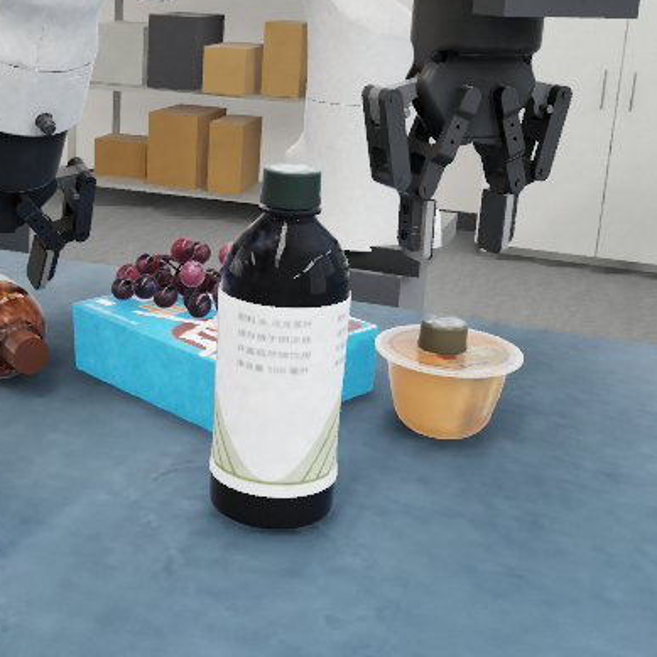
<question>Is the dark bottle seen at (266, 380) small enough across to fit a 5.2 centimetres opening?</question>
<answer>no</answer>
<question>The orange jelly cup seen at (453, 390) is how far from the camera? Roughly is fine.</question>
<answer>Depth: 65 centimetres.</answer>
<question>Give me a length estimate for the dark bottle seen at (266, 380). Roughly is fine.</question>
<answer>close to 16 centimetres</answer>
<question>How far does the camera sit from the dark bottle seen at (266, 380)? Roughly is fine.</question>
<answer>Looks like 54 centimetres.</answer>
